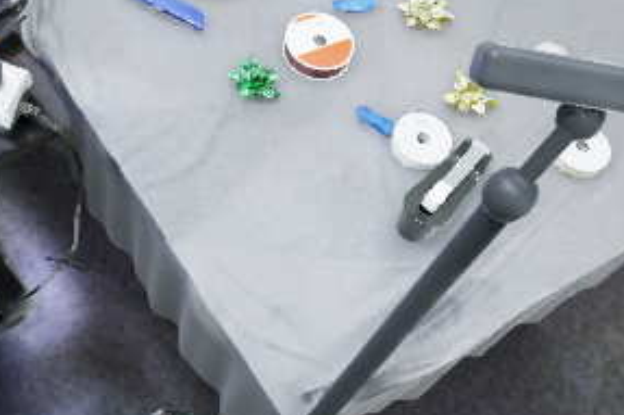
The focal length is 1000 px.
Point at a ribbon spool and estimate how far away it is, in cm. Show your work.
Pixel: (307, 46)
Endpoints: (283, 46), (353, 46)
Span in pixels = 353 - 283 = 70 px
Actual span: about 10.2 cm
Depth = focal length * actual span / span in pixels = 1000 * 10.2 / 70 = 145.7 cm
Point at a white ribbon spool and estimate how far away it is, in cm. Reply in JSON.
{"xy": [429, 157], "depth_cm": 136.4}
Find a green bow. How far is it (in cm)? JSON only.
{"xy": [255, 83], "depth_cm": 137.2}
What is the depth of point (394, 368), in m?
1.25
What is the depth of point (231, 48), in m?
1.42
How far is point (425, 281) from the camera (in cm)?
85.4
